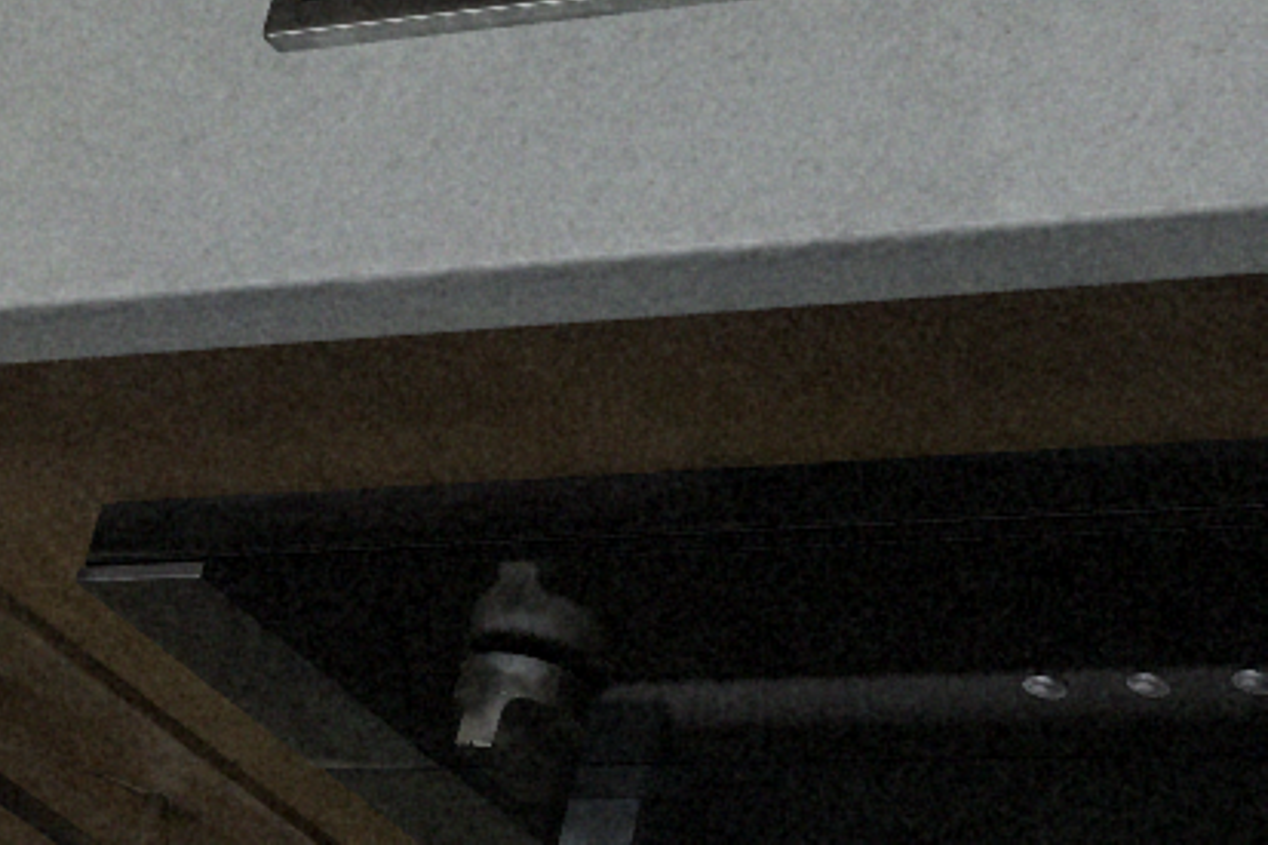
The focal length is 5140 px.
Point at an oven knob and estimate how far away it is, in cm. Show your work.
Position in the image: (523, 757)
Endpoints: (500, 786), (537, 649)
Apparent size = sqrt((537 - 500)^2 + (786 - 649)^2) = 142 px
Actual size ≈ 4.0 cm
Distance from the camera = focal length * actual size / apparent size = 5140 * 4.0 / 142 = 144.8 cm
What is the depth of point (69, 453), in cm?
143.6
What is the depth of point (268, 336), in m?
1.280
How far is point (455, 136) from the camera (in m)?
1.242
